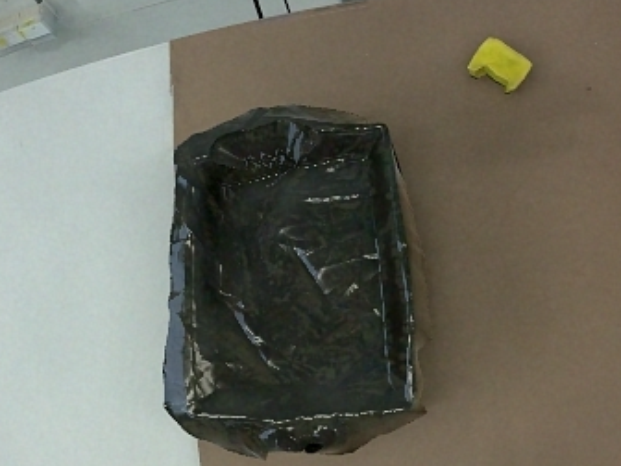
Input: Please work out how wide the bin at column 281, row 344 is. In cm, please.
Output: 28.2 centimetres.
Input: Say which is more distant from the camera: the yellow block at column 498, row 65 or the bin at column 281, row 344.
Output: The yellow block.
